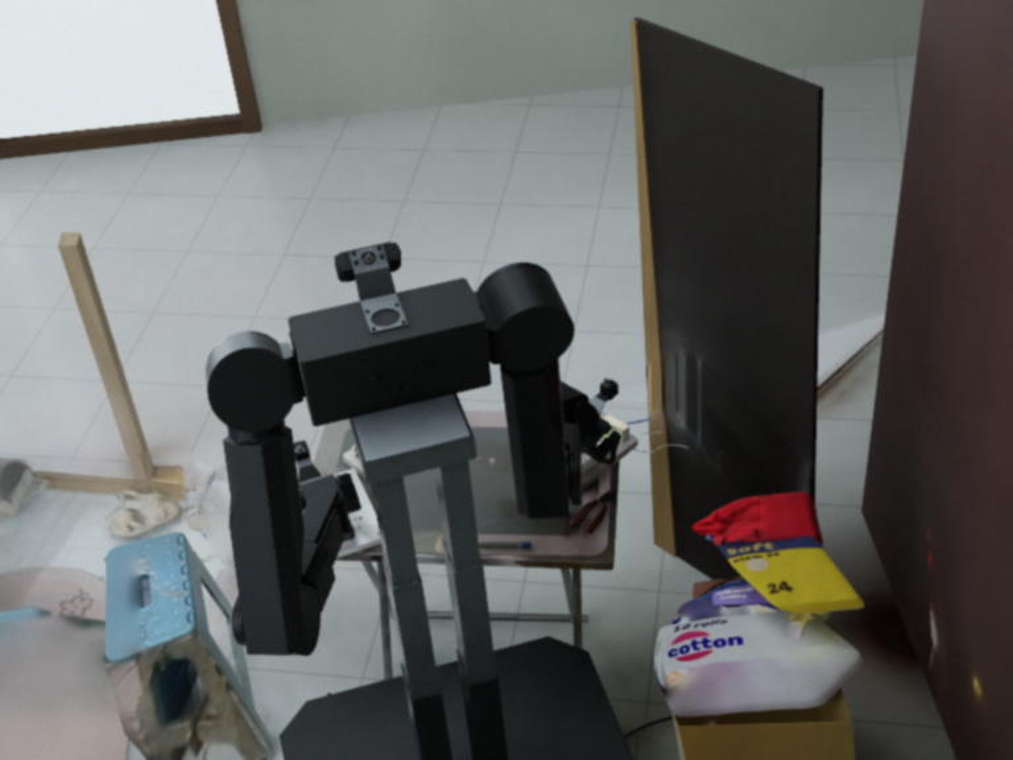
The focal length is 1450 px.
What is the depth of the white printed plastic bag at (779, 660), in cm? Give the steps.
Physical span: about 35.6 cm
Edge pixels: (654, 670), (859, 654)
Span in pixels = sqrt((859 - 654)^2 + (670 - 654)^2) = 206 px
Distance = focal length * physical span / span in pixels = 1450 * 35.6 / 206 = 250.6 cm
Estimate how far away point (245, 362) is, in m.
1.966
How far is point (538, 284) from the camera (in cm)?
205.3
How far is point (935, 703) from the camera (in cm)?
294.0
